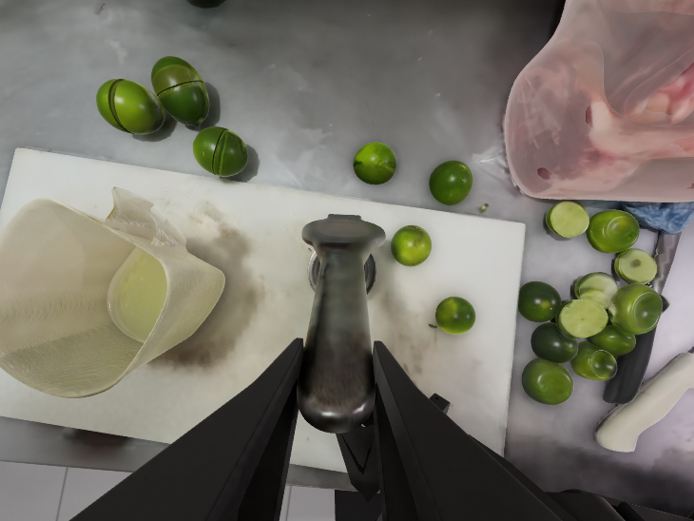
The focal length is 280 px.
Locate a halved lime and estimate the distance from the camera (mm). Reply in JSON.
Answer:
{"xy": [568, 221], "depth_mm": 301}

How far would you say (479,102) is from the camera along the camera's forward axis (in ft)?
1.098

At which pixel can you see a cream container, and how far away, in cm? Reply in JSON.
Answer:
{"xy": [69, 282], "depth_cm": 24.6}

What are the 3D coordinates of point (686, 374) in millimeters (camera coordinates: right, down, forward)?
(358, 120, 294)

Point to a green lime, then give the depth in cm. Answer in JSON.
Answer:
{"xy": [405, 251], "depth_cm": 28.8}

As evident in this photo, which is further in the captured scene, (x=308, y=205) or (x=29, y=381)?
(x=308, y=205)

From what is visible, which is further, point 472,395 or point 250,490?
point 472,395

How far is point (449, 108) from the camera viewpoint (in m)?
0.333

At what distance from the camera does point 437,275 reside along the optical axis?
12.01 inches

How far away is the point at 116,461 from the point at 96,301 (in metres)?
0.177

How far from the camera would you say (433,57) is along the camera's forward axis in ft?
1.112

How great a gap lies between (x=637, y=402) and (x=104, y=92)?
63.5 cm

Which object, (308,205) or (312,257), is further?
(308,205)

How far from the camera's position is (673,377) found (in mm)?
295

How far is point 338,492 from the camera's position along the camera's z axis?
834 millimetres

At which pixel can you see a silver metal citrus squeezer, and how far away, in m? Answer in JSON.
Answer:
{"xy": [334, 341], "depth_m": 0.108}

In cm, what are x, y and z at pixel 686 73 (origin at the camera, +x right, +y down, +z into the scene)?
(23.4, -12.8, 19.3)

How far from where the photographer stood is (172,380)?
29.2 centimetres

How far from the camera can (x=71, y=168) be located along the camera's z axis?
30.9 centimetres

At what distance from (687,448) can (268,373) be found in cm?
48.6

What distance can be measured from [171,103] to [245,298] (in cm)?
22.0
